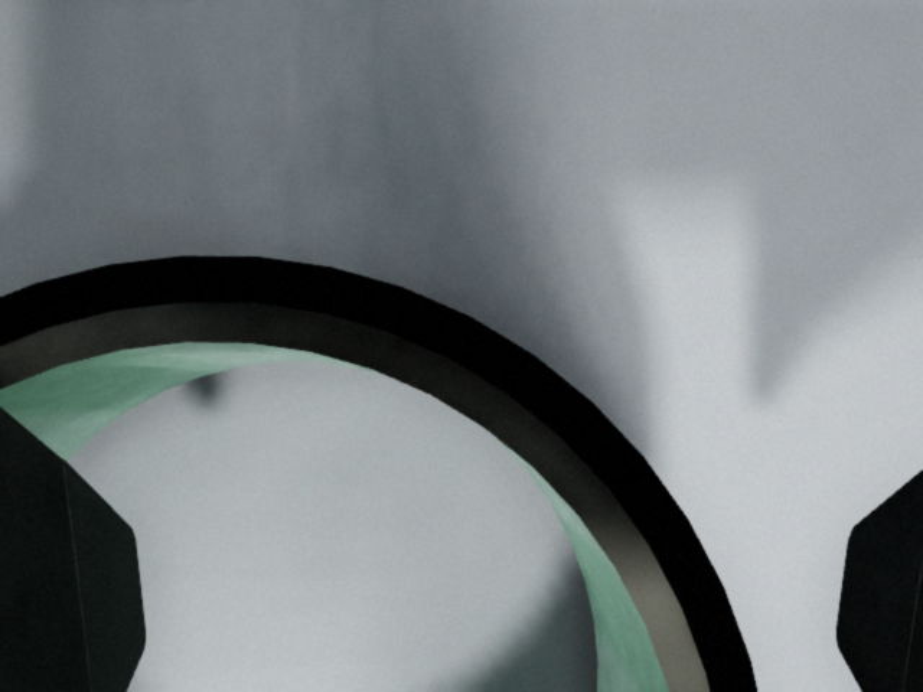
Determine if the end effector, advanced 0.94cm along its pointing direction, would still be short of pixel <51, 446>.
Yes.
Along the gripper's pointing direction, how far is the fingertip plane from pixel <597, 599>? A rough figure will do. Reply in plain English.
To be level with pixel <597, 599>, the gripper must still advance 2cm.
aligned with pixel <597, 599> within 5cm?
Yes.
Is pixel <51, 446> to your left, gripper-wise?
Yes.
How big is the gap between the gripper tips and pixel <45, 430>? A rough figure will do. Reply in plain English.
The Euclidean distance from the gripper fingertips to pixel <45, 430> is 5cm.
